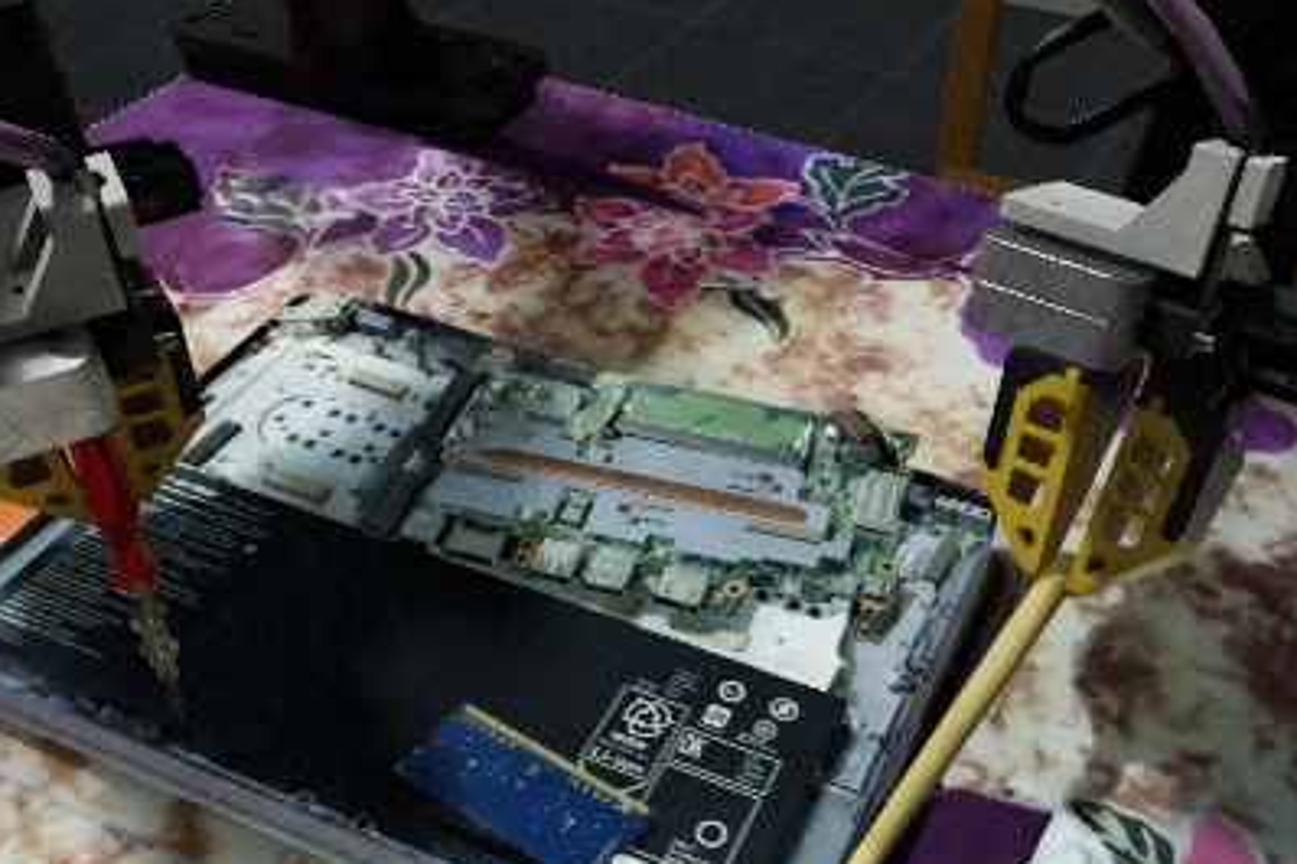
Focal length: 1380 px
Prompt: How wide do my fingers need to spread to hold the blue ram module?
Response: That'd be about 3 cm.

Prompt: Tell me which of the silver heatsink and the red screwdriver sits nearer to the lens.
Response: Should be the red screwdriver.

